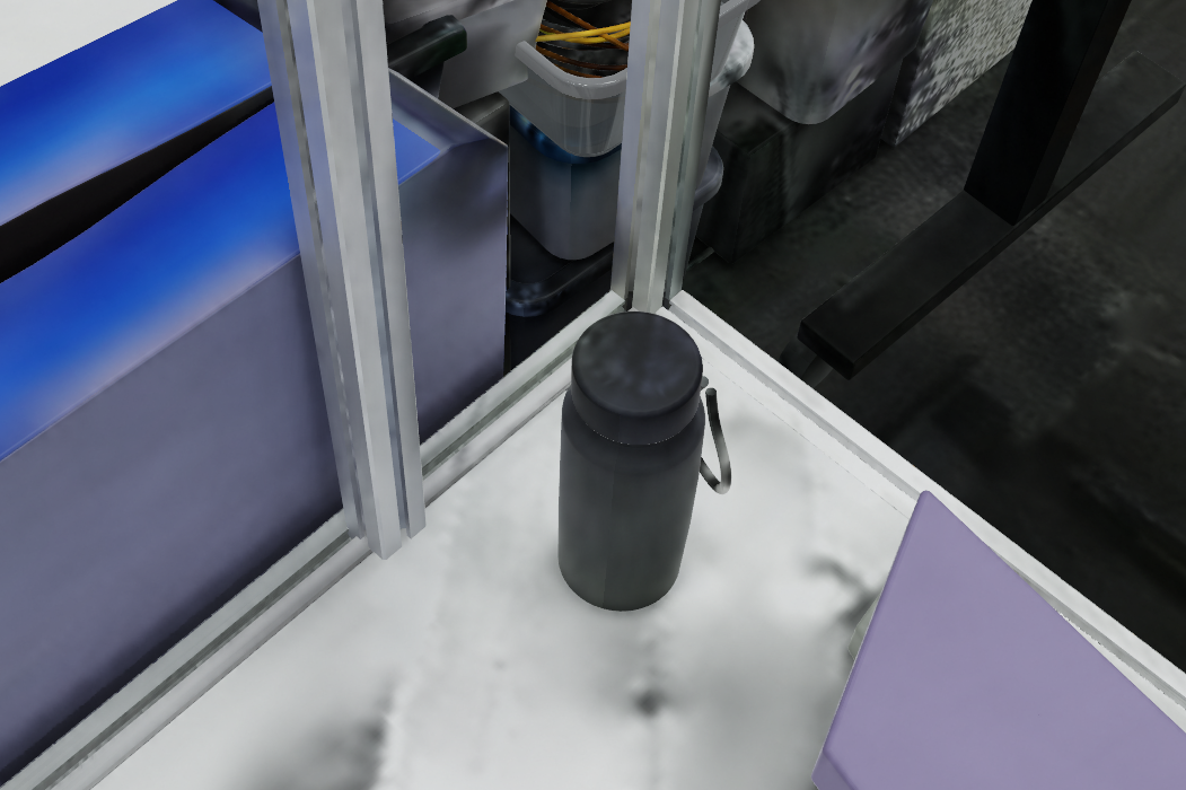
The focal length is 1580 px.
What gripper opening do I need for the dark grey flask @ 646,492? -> 3.8 inches
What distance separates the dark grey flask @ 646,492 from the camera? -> 34.0 inches
